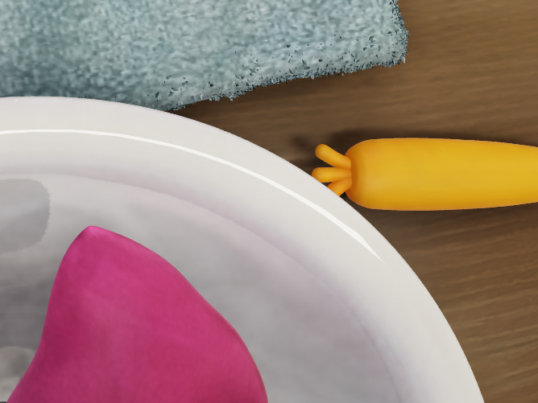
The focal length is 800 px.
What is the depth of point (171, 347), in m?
0.16
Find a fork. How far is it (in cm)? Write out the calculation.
Pixel: (490, 175)
Edge pixels: (503, 142), (503, 206)
Size in pixels = 206 − 142 = 64 px
Real size ≈ 2.0 cm
Depth = focal length × real size / size in pixels = 800 × 2.0 / 64 = 25.0 cm
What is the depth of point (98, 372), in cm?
15.4
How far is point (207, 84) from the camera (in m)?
0.21
